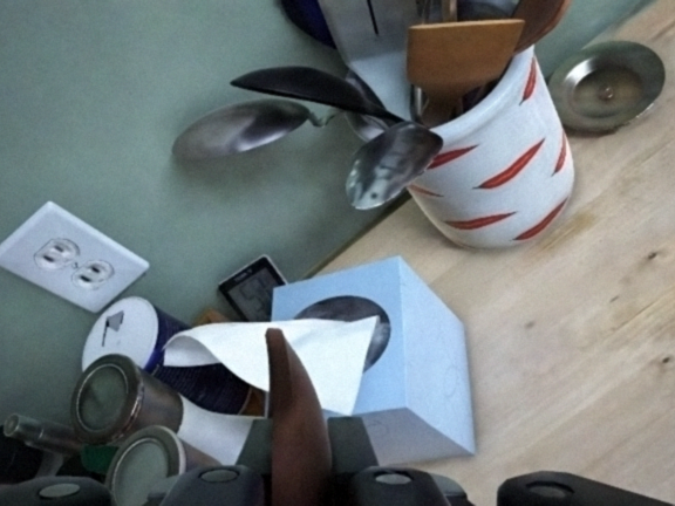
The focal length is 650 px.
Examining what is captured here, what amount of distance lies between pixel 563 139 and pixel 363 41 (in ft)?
0.605

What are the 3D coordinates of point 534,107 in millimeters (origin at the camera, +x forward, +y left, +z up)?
(470, -141, 105)

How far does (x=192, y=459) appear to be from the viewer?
40.9 centimetres

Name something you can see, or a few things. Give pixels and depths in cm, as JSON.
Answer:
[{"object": "steel ladle", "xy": [245, 134], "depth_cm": 44.9}, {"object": "wooden turner", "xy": [452, 50], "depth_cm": 37.7}, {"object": "dark wooden spoon", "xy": [311, 465], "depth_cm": 9.2}, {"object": "small round lid", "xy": [579, 94], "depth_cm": 61.0}]

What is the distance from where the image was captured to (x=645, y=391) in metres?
0.473

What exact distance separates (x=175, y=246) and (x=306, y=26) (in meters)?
0.227

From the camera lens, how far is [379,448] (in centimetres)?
49.1

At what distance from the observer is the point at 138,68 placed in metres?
0.460

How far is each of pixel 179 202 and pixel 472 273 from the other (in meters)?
0.266

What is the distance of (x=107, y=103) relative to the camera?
1.532 ft

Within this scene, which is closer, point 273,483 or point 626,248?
point 273,483

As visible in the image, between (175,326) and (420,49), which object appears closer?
(420,49)

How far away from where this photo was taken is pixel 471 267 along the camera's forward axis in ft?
1.928

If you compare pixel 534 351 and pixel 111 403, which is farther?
pixel 534 351

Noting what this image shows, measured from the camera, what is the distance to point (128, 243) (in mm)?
558

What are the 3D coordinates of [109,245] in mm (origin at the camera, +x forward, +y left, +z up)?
(542, 193, 6)

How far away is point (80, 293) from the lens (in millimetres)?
561

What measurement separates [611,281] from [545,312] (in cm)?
5.5
